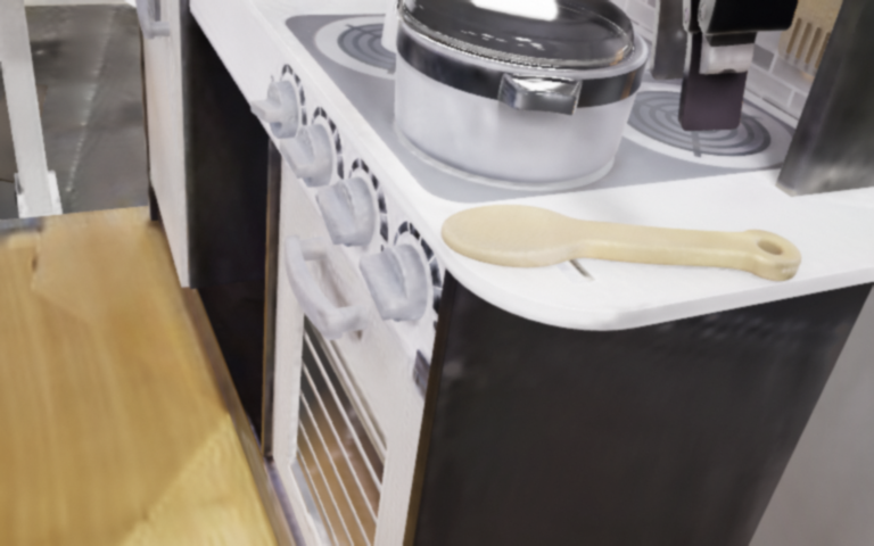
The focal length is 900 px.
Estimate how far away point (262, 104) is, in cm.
60.8
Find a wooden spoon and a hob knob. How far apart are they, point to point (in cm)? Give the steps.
Wooden spoon: pixel (550, 241), depth ≈ 37.4 cm
Hob knob: pixel (355, 212), depth ≈ 48.8 cm
Offset in the image plane ≈ 9.4 cm
Depth offset = 48.8 − 37.4 = 11.4 cm
Distance = √(offset in the image plane² + depth offset²) = √(9.4² + 11.4²) = 14.8 cm
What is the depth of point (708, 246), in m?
0.386
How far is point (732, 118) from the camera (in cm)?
33.2
